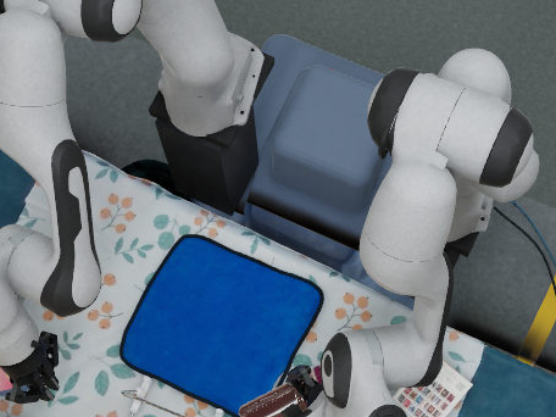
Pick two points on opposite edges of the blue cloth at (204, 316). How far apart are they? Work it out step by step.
Physical span ~ 30.5 cm
Edges: (145, 288), (293, 359)
Apparent span = sqrt((293 - 145)**2 + (359 - 288)**2) = 164 px
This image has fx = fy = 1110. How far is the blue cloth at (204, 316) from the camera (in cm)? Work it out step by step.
Distance from the camera = focal length * physical span / apparent span = 1110 * 30.5 / 164 = 206.4 cm
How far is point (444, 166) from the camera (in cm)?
139.9
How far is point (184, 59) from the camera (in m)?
1.74
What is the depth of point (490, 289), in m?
2.83
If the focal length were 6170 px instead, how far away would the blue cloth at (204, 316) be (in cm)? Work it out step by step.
Distance from the camera = focal length * physical span / apparent span = 6170 * 30.5 / 164 = 1147.5 cm
